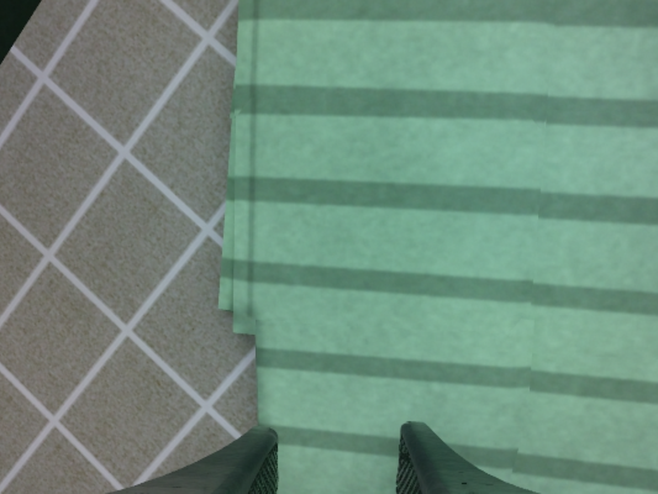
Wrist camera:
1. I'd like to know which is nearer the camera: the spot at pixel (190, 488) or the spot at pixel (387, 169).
spot at pixel (190, 488)
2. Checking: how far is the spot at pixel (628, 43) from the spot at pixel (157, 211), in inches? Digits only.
6
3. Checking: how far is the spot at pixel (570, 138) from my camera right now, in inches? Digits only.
6
